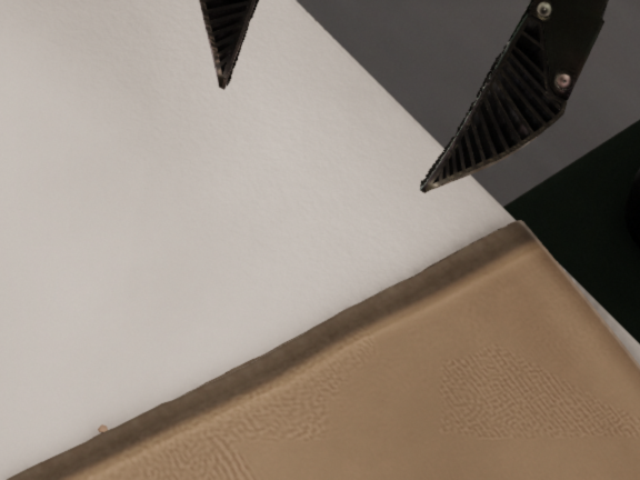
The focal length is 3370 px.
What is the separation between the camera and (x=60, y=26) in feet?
4.25

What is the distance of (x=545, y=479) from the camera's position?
1.21m

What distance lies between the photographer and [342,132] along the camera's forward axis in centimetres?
128.4

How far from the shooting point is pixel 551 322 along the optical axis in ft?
4.07

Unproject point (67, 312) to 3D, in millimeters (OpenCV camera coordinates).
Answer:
(-92, 26, 1224)

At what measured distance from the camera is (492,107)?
112.3 centimetres

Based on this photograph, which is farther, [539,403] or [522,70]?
[539,403]

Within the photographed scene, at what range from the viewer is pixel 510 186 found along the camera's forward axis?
7.315 feet

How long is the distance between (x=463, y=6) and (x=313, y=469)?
1.14 metres

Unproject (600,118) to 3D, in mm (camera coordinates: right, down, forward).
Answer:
(189, -82, 2268)

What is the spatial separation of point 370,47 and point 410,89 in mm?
42

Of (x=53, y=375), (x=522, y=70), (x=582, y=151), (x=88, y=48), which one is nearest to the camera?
(x=522, y=70)

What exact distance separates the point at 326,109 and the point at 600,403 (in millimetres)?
162

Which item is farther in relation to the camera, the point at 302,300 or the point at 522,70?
the point at 302,300

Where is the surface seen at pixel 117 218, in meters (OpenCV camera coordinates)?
(-0.075, -0.008, 1.249)

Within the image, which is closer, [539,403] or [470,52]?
[539,403]

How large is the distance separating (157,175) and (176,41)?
2.48 inches

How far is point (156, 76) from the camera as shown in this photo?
50.68 inches

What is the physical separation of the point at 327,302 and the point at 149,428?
3.48 inches

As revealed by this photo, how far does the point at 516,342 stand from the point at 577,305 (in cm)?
2.9

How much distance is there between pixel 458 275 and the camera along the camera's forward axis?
4.092 feet

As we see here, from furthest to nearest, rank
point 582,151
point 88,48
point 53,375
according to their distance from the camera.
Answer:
point 582,151 > point 88,48 > point 53,375

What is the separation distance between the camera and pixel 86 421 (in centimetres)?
120.0
